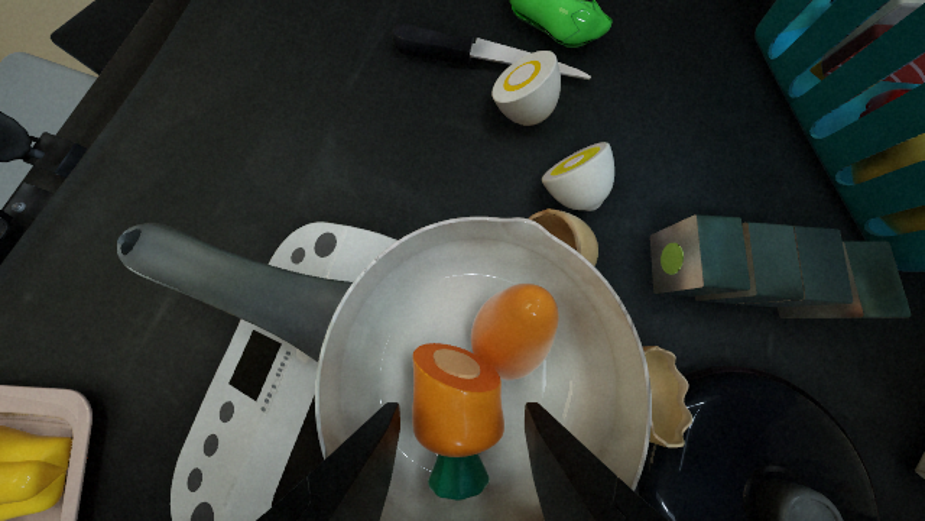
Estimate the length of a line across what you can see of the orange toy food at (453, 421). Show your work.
Physical size: about 3.2 cm
Edge pixels: (412, 421), (504, 421)
Size in the image = 504 - 412 = 92 px
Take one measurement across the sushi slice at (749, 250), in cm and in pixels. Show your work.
Physical size: about 3.9 cm
Edge pixels: (749, 222), (749, 302)
Size in the image = 302 - 222 = 80 px
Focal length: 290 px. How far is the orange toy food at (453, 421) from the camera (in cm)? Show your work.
Depth = focal length * physical size / size in the image = 290 * 3.2 / 92 = 10.1 cm
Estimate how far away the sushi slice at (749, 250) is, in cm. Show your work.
Depth = focal length * physical size / size in the image = 290 * 3.9 / 80 = 14.1 cm
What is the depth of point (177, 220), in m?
0.18
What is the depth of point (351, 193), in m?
0.19
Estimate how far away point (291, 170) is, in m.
0.19
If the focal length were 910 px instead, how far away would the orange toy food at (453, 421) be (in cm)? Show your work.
Depth = focal length * physical size / size in the image = 910 * 3.2 / 92 = 31.7 cm
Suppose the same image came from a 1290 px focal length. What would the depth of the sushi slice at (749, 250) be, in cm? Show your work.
Depth = focal length * physical size / size in the image = 1290 * 3.9 / 80 = 62.9 cm
